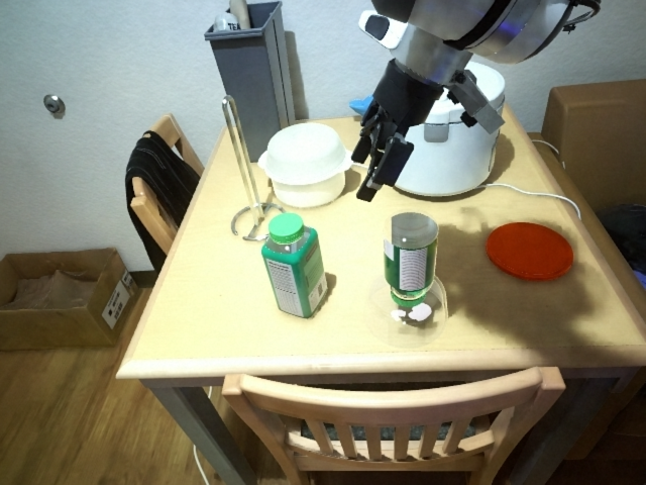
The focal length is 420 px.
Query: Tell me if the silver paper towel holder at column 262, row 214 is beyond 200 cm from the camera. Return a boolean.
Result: False
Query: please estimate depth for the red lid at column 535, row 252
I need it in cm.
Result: 83.0
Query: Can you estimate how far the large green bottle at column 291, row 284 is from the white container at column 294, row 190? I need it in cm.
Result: 33.2
